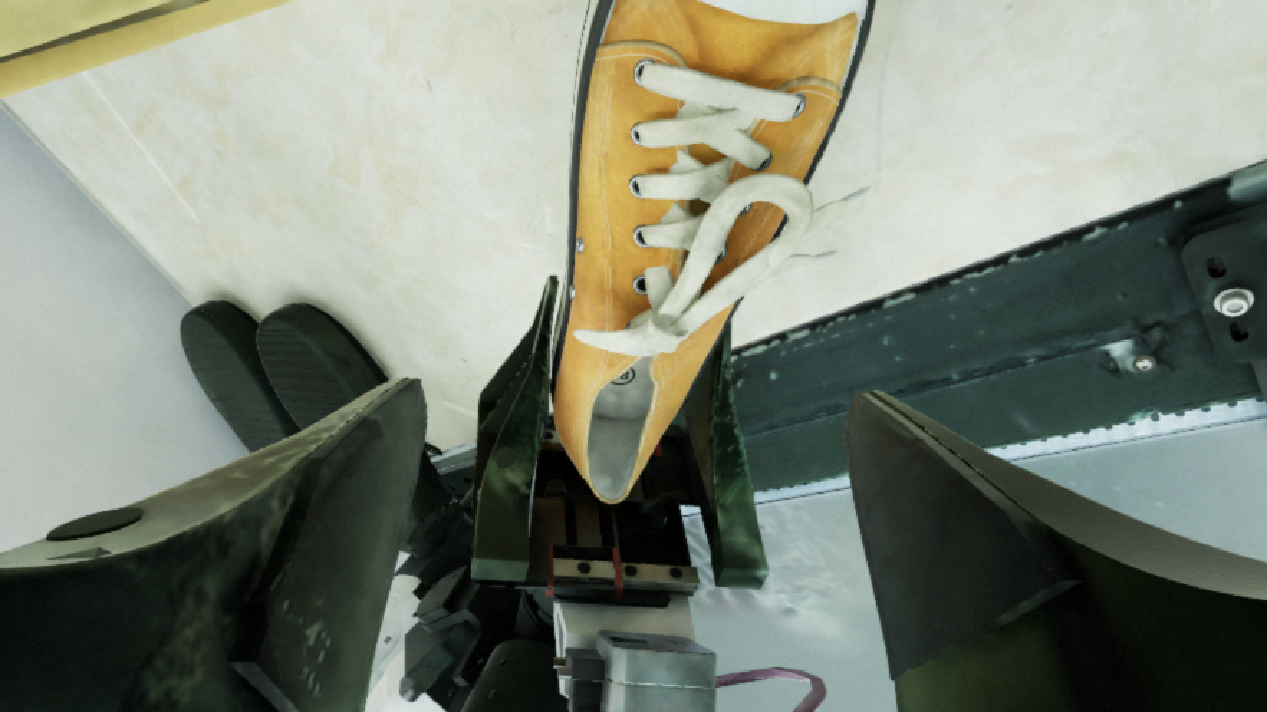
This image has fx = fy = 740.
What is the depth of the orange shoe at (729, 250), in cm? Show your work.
True span ≈ 9.3 cm
Opposite edges: (567, 237), (824, 259)
Span in pixels = √((824 − 567)² + (259 − 237)²) = 258 px
Depth = focal length × true span ÷ span in pixels = 740 × 9.3 ÷ 258 = 26.7 cm
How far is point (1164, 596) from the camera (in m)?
0.067
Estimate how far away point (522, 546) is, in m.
0.287
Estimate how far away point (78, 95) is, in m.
0.615
